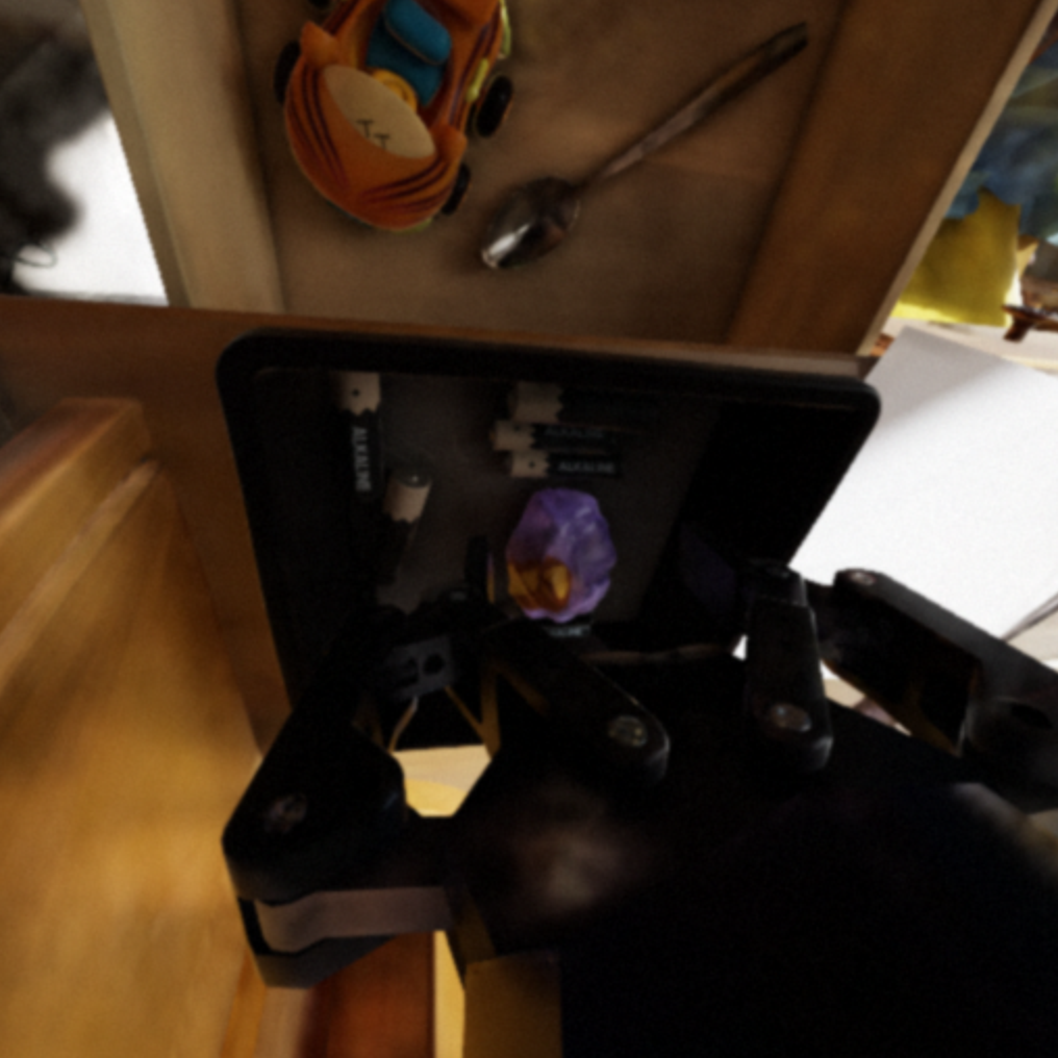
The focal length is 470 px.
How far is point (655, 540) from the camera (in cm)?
21.5
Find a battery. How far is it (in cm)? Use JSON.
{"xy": [355, 434], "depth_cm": 14.7}
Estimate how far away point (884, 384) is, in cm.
19.0
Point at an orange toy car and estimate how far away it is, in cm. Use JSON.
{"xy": [407, 146], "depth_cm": 20.7}
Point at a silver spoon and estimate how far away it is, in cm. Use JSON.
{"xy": [532, 221], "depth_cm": 28.6}
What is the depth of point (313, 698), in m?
0.09
